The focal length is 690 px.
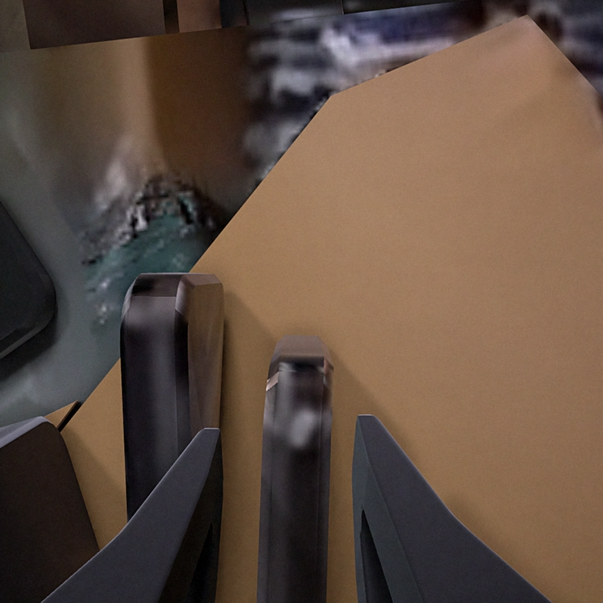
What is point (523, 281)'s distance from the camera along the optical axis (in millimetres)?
174

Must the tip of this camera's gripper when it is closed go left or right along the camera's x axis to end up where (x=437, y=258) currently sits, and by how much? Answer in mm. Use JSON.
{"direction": "right", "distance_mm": 37}

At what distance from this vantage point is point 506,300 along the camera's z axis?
0.174 m

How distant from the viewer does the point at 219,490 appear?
0.367 feet

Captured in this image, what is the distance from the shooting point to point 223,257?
17.3cm

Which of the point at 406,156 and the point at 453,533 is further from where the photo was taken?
the point at 406,156

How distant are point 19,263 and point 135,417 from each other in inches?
2.94

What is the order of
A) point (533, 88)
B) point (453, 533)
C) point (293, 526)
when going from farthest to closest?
point (533, 88), point (293, 526), point (453, 533)

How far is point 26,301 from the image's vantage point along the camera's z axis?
0.551 feet

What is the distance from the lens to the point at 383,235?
0.569 feet

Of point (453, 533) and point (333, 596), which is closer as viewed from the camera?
point (453, 533)

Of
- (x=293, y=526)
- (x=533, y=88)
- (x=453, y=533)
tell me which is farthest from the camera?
(x=533, y=88)

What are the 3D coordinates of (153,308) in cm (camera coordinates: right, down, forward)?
(-2.4, 0.1, 11.2)

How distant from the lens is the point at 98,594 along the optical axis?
0.067 metres

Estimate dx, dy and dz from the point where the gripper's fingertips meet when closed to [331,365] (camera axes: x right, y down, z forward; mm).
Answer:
(8, -13, 9)

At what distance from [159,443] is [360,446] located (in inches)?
1.30

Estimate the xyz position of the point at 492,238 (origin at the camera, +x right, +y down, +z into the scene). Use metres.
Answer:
(0.048, -0.016, 0.174)

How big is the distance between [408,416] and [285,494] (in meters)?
0.068

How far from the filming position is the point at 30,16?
0.931m

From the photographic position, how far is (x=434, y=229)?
0.569ft

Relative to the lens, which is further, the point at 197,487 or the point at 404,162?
the point at 404,162

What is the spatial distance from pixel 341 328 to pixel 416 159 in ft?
0.152

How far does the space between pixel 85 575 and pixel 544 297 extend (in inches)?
5.38

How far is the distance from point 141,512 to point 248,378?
0.092 m

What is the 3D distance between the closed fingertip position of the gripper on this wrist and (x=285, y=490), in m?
0.007

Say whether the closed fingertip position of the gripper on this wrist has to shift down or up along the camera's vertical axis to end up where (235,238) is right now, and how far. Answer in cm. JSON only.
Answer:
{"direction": "up", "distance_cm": 4.0}

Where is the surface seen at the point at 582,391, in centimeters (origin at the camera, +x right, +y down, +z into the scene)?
(7.2, 2.3, 17.6)
